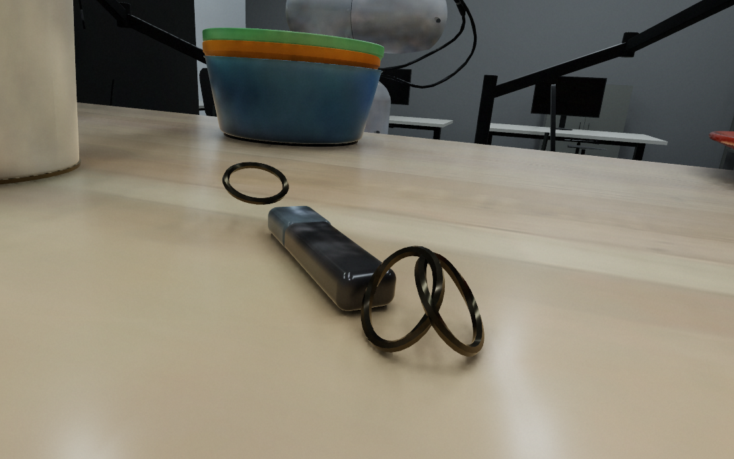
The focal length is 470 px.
| 3D distance between the key fob located at (351, 275) and the orange bowl located at (272, 47) | 0.215 m. |
| farther of point (290, 172) and the blue bowl located at (253, 111) | The blue bowl located at (253, 111). |
| range to point (487, 260) | 0.118 m. |
| depth reading for the orange bowl located at (272, 47) | 0.261 m. |
| distance point (711, 319) to the blue bowl located at (253, 111) | 0.244 m. |
| point (692, 253) vs the key fob located at (351, 275) closest | The key fob located at (351, 275). |
| point (711, 319)/point (243, 436) farther from lens | Point (711, 319). |
| camera depth of point (676, 265) | 0.127 m. |
